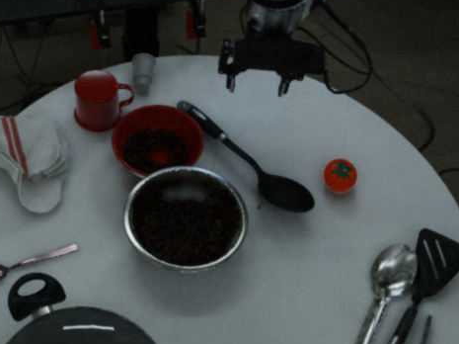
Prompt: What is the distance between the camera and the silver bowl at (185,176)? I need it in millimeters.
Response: The silver bowl at (185,176) sits about 1156 mm away.

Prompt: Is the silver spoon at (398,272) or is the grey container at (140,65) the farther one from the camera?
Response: The grey container.

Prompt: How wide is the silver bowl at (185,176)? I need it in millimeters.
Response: About 199 mm across.

